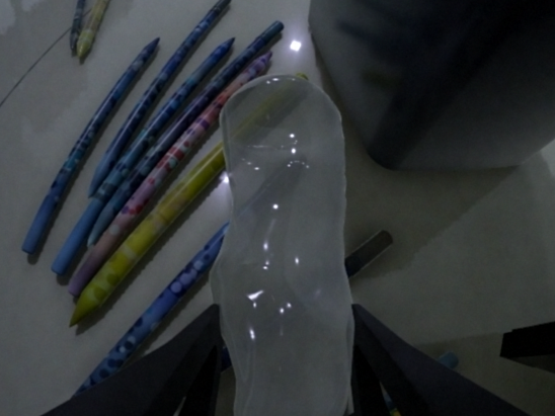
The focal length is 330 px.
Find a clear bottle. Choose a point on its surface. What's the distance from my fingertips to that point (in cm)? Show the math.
Where the fingertips would meet: pixel (285, 317), depth ≈ 11.4 cm
Clear bottle: pixel (300, 409), depth ≈ 9.0 cm
Ahead = object depth - fingertip depth = 9.0 - 11.4 = -2.4 cm
Right of the fingertips ≈ 0.3 cm
Down from the fingertips ≈ 2.3 cm
Straight-line distance = √(ahead² + right² + down²) = √((-2.4)² + 0.3² + 2.3²) = 3.3 cm
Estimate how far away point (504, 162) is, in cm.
16.3
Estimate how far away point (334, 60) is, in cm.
16.7
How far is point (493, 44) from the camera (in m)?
0.074
